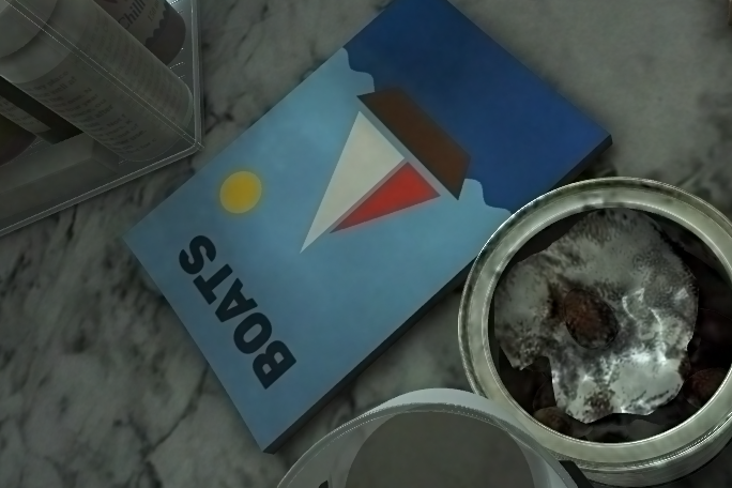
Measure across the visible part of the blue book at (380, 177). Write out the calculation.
Real span ≈ 19.0 cm
Endpoints: (198, 345), (513, 56)
Span in pixels = √((513 - 198)² + (345 - 56)²) = 427 px
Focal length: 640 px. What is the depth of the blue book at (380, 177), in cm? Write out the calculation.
Depth = focal length × real span / span in pixels = 640 × 19.0 / 427 = 28.5 cm
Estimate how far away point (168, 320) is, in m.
0.310
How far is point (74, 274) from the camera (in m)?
0.342
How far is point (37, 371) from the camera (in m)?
0.325
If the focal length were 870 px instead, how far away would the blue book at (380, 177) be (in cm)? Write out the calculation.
Depth = focal length × real span / span in pixels = 870 × 19.0 / 427 = 38.7 cm
